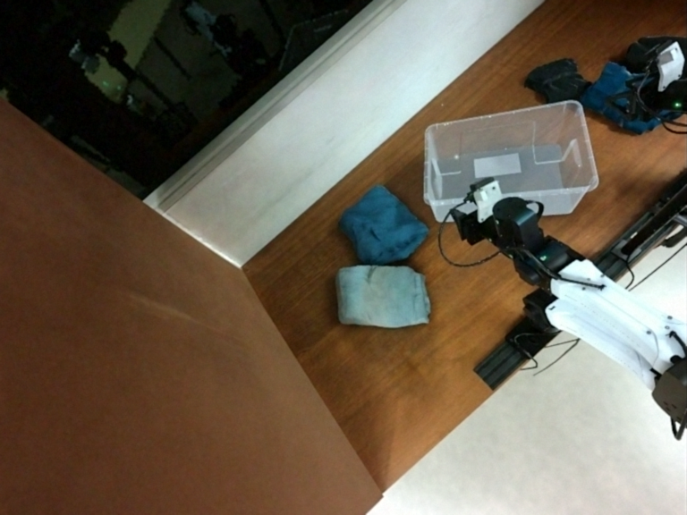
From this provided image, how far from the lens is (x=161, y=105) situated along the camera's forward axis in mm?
752

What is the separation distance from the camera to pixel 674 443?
44.95 inches

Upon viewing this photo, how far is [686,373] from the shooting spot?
0.390 meters

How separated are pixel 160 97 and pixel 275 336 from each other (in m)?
0.666

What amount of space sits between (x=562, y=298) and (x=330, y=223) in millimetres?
724

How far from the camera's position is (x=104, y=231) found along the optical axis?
1.803 feet

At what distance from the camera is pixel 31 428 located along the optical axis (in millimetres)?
238

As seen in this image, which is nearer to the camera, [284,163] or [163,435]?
[163,435]

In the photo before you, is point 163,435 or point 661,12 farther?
point 661,12

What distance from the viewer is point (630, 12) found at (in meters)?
1.048

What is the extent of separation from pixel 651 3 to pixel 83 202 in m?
1.662

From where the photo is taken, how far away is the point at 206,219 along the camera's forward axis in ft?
3.142

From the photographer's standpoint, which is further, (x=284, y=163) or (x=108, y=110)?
(x=284, y=163)

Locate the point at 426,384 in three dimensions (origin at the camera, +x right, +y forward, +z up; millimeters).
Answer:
(206, 810, -315)

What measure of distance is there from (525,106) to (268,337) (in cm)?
106.0

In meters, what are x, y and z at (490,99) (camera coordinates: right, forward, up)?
(0.495, 1.096, 0.531)

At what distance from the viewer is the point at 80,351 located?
32.7 cm
